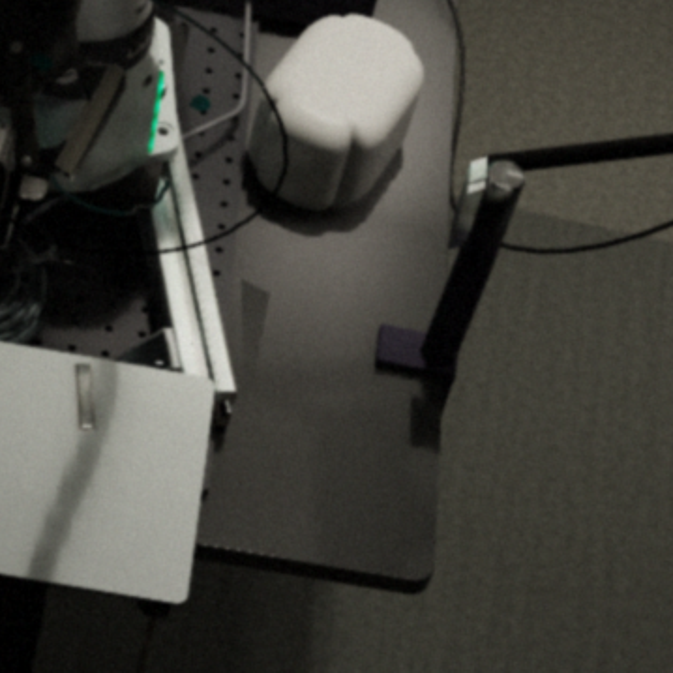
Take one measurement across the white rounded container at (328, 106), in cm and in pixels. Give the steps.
Real span: about 12.4 cm
Opposite edges: (274, 69), (394, 153)
Span in pixels = sqrt((394 - 274)^2 + (153 - 69)^2) = 146 px
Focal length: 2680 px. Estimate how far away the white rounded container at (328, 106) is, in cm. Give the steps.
Depth = focal length * real span / span in pixels = 2680 * 12.4 / 146 = 227.6 cm
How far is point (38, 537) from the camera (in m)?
1.836
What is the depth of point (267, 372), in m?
2.042
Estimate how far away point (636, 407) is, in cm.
310.7
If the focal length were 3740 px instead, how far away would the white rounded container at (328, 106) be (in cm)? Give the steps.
Depth = focal length * real span / span in pixels = 3740 * 12.4 / 146 = 317.6 cm
